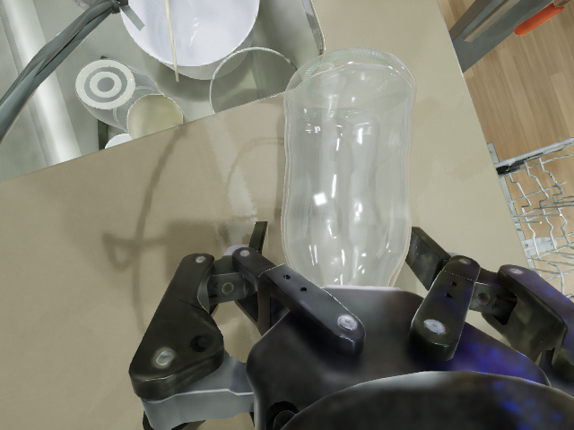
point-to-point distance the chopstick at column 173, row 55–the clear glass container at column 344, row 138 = 30.1 centimeters
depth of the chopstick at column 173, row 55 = 31.3 centimeters
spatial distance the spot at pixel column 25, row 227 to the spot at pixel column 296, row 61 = 30.5 centimeters
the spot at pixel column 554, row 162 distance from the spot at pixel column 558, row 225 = 27.7 centimeters
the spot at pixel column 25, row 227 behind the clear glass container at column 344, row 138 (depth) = 6.9 centimeters
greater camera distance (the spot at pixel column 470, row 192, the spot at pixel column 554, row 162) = The spot at pixel column 554, row 162
